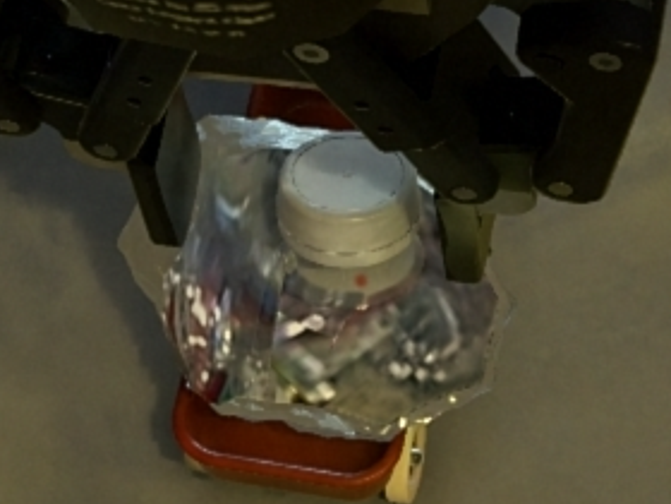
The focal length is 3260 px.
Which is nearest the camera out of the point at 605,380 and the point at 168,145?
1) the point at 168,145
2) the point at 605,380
1

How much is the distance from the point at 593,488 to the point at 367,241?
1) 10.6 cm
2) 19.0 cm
1

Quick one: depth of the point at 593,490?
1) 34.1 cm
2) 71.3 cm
2

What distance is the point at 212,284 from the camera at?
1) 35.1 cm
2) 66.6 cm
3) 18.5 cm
2

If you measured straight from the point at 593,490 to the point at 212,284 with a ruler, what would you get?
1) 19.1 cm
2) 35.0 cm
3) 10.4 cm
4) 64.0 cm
3

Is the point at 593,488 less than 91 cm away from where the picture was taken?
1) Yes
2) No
1

